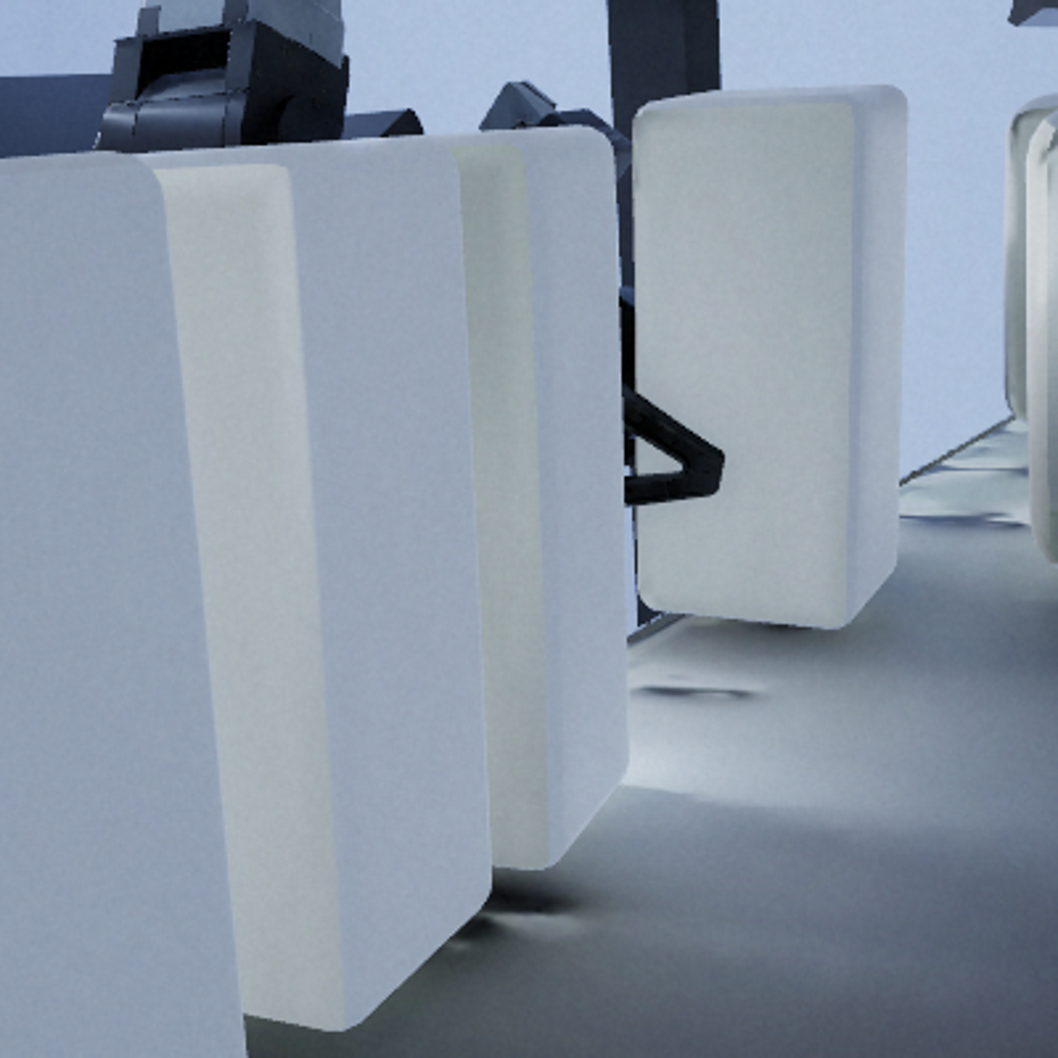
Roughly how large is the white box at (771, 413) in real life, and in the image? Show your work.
True span ≈ 16.7 cm
Opposite edges: (771, 87), (771, 621)
Apparent span = 621 - 87 = 534 px
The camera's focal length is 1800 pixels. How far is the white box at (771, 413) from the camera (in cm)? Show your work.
Depth = focal length · true span / apparent span = 1800 · 16.7 / 534 = 56.3 cm
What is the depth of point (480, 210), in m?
0.38
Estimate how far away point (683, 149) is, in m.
0.56
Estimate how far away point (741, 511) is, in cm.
57.7
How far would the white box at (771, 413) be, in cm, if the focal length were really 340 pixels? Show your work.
Depth = focal length · true span / apparent span = 340 · 16.7 / 534 = 10.6 cm
